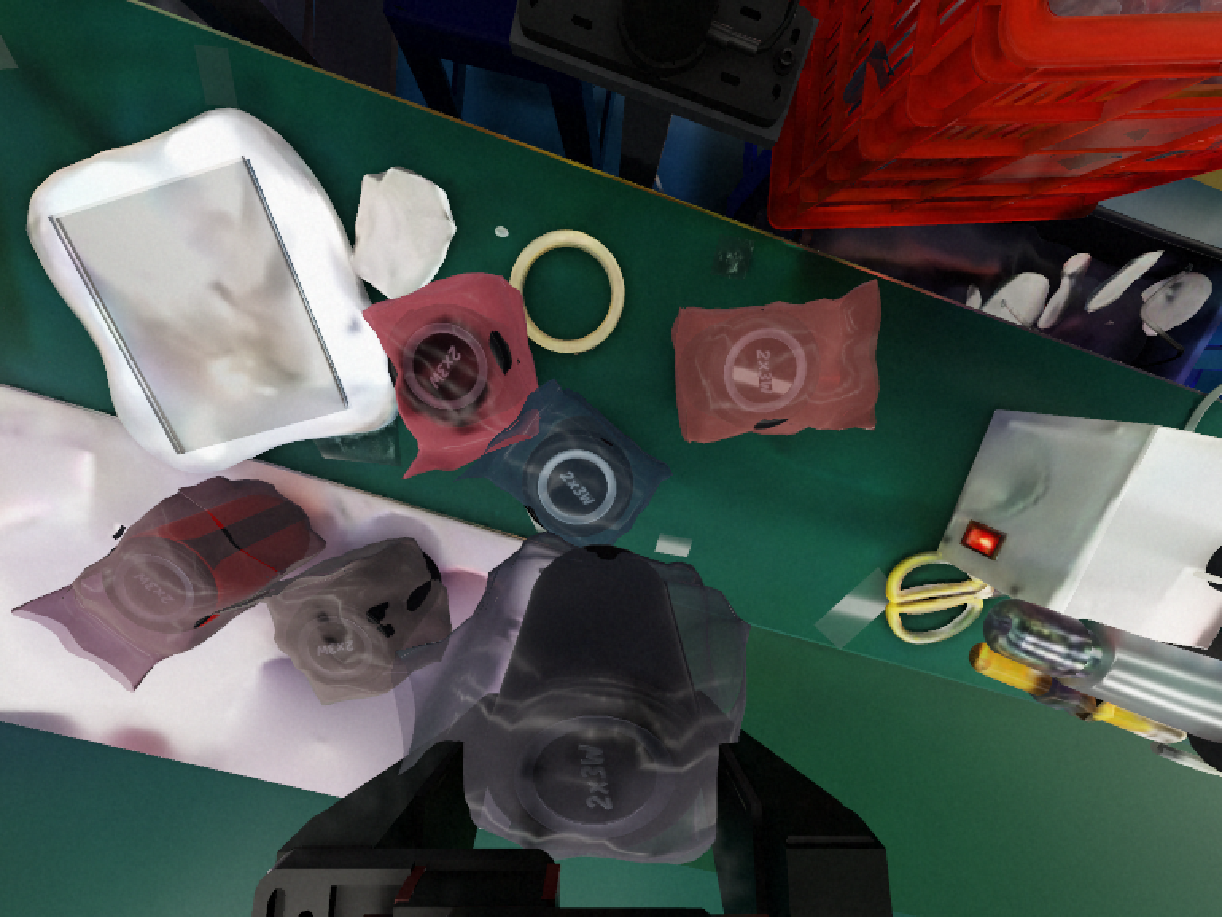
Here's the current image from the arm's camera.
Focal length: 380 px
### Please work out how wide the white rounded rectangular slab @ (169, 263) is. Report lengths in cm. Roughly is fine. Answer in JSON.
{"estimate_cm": 16}

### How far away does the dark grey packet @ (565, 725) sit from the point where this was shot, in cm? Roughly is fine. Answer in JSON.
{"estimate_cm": 12}

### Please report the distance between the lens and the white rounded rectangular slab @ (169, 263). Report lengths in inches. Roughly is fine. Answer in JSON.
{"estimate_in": 12}

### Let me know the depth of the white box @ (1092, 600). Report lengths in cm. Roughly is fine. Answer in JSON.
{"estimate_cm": 28}

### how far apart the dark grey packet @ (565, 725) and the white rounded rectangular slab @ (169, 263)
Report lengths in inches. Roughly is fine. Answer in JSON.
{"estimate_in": 17}

